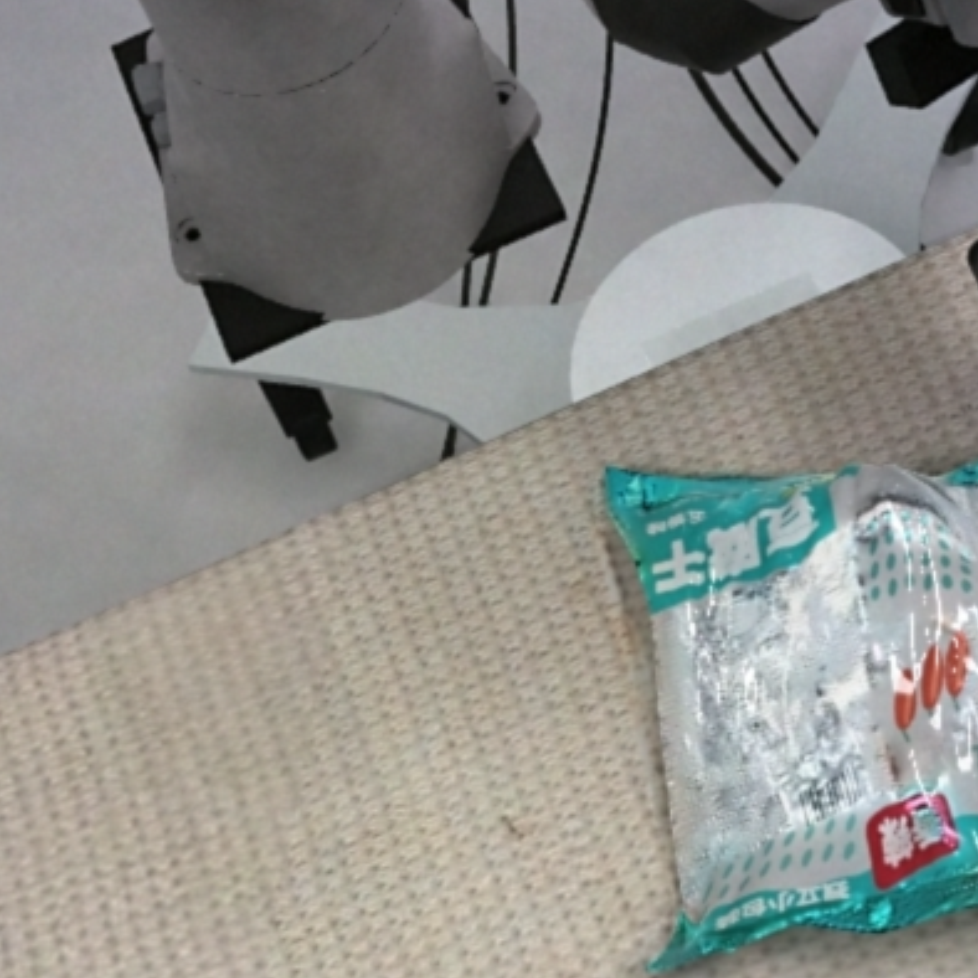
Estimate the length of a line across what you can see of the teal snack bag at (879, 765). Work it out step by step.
True size: about 19.0 cm
Opposite edges: (855, 464), (893, 930)
Apparent size = sqrt((893 - 855)^2 + (930 - 464)^2) = 468 px
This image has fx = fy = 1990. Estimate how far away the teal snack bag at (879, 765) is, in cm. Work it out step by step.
Distance = focal length * true size / apparent size = 1990 * 19.0 / 468 = 80.8 cm
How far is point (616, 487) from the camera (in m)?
0.86
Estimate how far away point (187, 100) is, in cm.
85.0
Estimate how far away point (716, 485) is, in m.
0.86
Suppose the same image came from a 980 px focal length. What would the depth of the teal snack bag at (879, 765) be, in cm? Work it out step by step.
Distance = focal length * true size / apparent size = 980 * 19.0 / 468 = 39.8 cm
